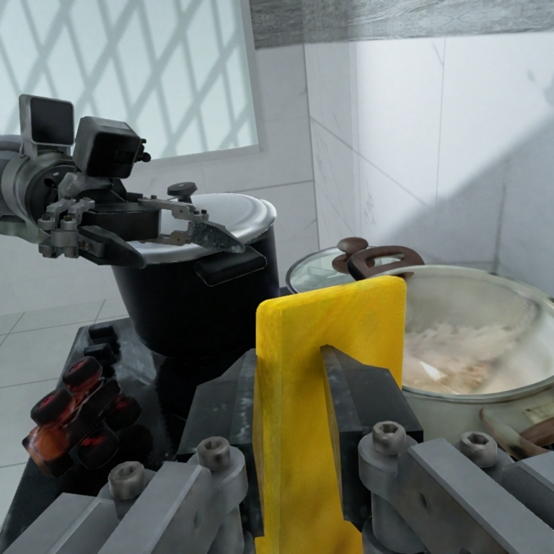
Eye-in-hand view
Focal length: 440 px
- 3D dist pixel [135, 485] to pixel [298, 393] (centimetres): 6.7
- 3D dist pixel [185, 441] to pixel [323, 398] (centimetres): 6.3
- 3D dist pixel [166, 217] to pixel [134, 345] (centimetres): 23.4
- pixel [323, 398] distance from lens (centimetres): 13.6
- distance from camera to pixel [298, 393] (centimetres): 12.6
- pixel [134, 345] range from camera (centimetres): 66.1
